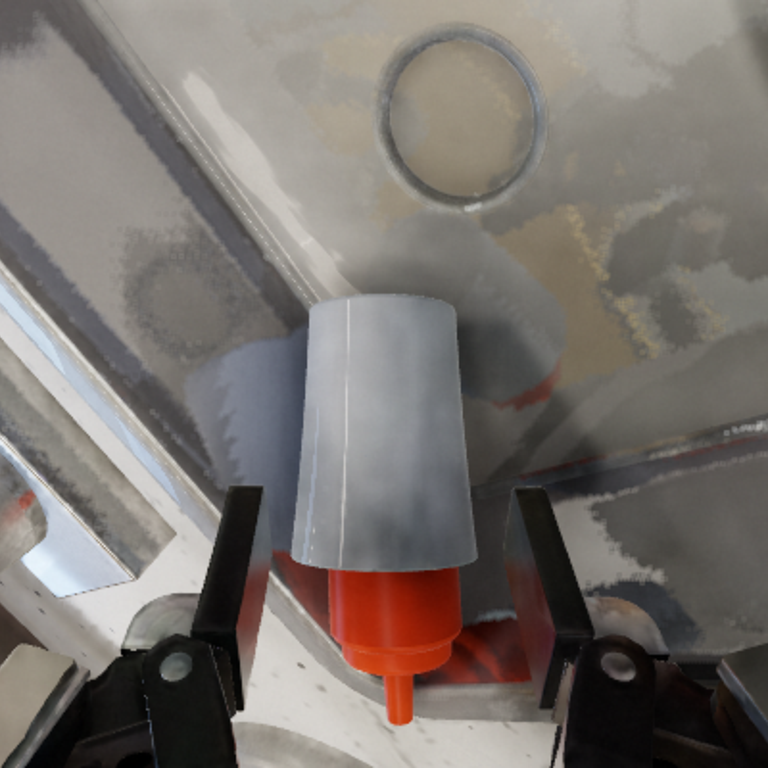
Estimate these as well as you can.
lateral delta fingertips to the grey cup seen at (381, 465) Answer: 0.1 cm left
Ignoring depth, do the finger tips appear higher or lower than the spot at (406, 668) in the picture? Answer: higher
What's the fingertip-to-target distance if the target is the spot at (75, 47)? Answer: around 14.4 cm
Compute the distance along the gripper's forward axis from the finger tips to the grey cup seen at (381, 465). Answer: around 1.5 cm
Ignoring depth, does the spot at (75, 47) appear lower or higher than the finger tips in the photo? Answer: higher
